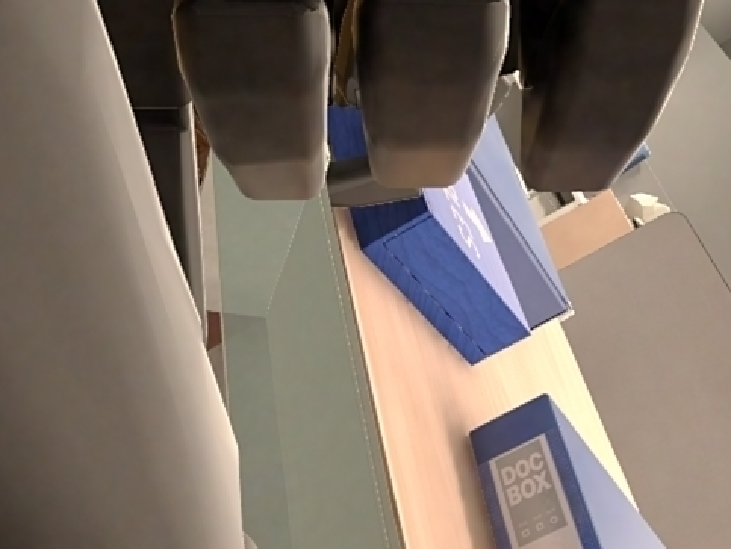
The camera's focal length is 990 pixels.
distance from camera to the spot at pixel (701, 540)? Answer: about 1.336 metres
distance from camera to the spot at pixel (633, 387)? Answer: about 1.536 metres
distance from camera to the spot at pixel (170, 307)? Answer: about 0.066 metres
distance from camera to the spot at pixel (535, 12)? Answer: about 0.116 metres
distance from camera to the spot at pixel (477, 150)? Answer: about 0.593 metres
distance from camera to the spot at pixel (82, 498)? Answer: about 0.051 metres
